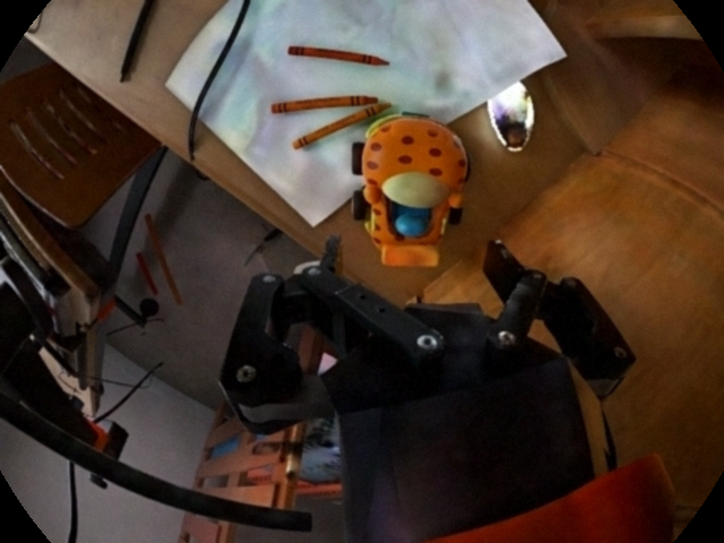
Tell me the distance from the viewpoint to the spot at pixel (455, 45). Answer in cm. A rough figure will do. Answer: 16
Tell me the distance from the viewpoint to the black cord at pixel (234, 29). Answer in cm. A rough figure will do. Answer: 16
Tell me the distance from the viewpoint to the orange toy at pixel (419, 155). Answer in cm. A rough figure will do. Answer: 18
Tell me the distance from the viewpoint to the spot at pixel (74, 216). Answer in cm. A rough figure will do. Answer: 24
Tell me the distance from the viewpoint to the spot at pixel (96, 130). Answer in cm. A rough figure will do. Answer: 30
